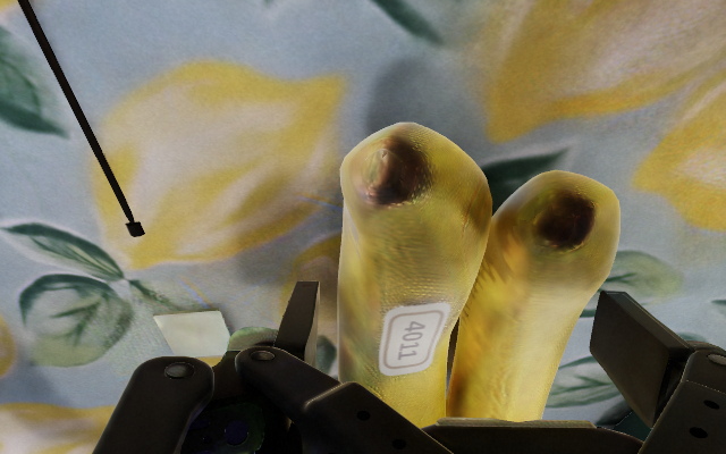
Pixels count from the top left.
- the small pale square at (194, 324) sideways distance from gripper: 9 cm to the left
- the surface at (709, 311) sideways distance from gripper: 10 cm to the right
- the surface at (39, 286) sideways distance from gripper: 14 cm to the left
